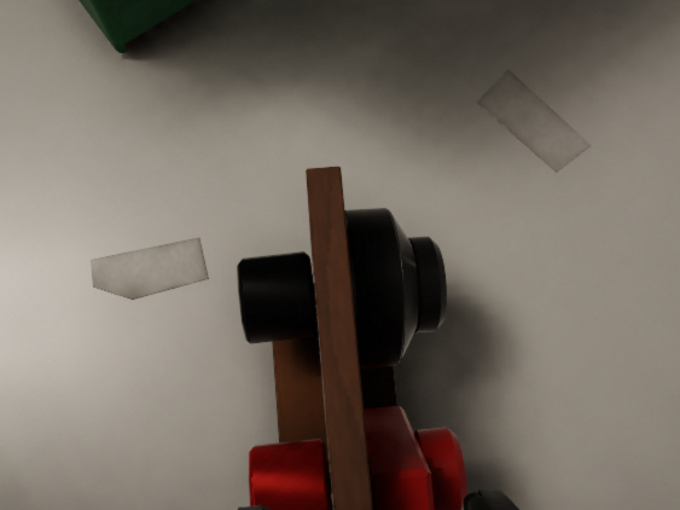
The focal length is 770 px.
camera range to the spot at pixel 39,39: 22 cm
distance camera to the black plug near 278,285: 15 cm
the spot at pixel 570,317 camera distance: 20 cm
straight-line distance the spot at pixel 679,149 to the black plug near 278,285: 13 cm
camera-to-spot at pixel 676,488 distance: 19 cm
